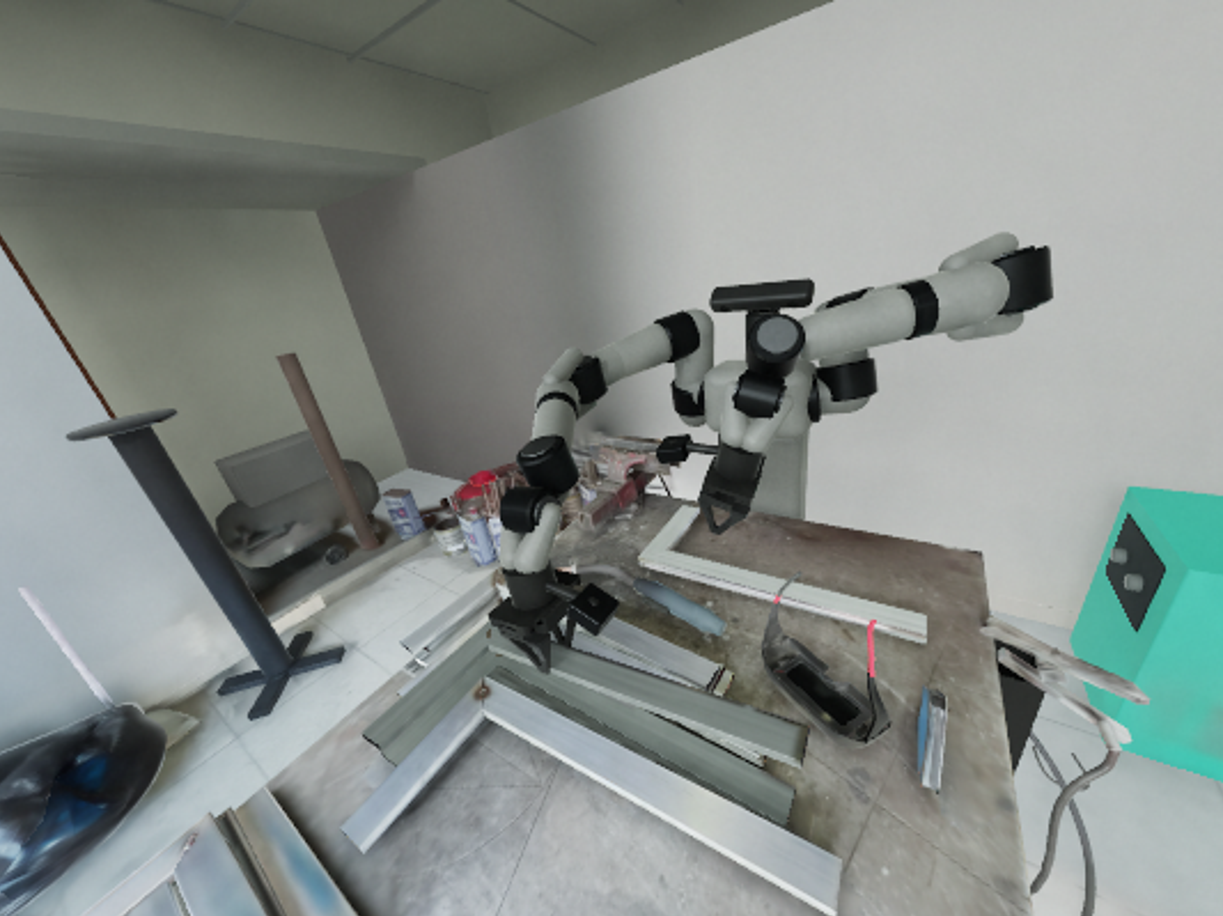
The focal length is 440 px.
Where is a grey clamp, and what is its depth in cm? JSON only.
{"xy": [1045, 676], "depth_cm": 56.6}
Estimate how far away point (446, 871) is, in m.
0.43
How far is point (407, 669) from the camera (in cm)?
66.2
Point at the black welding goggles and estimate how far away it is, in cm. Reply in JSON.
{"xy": [808, 682], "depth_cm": 54.4}
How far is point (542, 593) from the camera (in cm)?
50.2
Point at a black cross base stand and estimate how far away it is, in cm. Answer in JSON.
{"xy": [145, 464], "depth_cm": 145.6}
